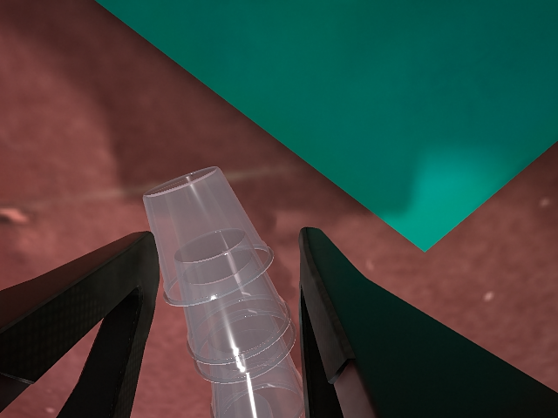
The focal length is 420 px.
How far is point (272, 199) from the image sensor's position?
0.513 feet

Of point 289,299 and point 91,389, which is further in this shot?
point 289,299

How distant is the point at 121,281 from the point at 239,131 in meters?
0.077

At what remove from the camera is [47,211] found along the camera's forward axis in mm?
159

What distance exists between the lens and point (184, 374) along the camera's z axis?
7.86 inches

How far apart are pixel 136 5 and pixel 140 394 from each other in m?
0.176

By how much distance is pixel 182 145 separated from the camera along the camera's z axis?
0.147 metres

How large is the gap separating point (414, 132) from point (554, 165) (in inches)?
2.22

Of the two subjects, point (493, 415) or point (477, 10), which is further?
point (477, 10)

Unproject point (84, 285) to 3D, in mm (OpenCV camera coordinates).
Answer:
(-32, 12, 67)

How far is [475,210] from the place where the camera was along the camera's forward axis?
15.8cm

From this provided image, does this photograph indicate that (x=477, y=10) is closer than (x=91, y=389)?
No

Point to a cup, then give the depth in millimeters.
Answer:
(205,253), 128 millimeters

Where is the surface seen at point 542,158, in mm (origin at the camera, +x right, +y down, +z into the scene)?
(94, -18, 148)

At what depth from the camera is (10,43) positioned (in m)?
0.131

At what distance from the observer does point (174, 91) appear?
13.8cm

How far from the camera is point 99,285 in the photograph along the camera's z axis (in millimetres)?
73

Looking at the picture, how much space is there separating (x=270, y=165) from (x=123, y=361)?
0.279ft
